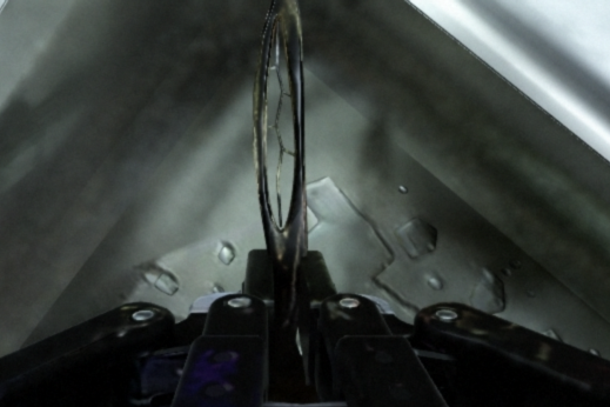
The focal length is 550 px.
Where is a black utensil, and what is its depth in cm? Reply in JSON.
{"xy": [277, 247], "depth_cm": 14.7}
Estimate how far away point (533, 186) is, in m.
0.23
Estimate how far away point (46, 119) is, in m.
0.21
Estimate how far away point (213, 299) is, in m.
0.13
